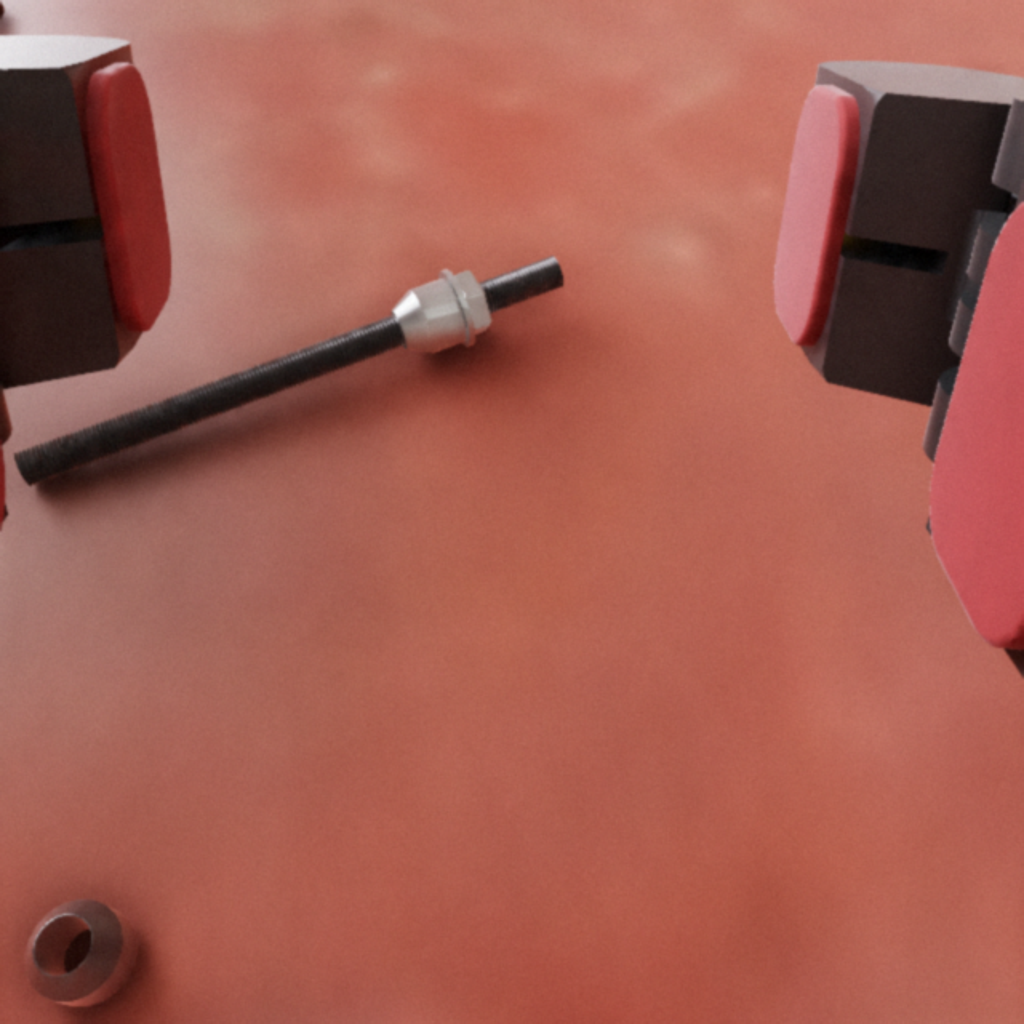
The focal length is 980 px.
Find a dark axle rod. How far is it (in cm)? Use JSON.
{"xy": [463, 317], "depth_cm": 24.1}
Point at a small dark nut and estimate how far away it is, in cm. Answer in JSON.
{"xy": [40, 967], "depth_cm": 16.5}
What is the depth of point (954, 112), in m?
0.116
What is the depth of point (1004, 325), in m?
0.082
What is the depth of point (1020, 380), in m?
0.078
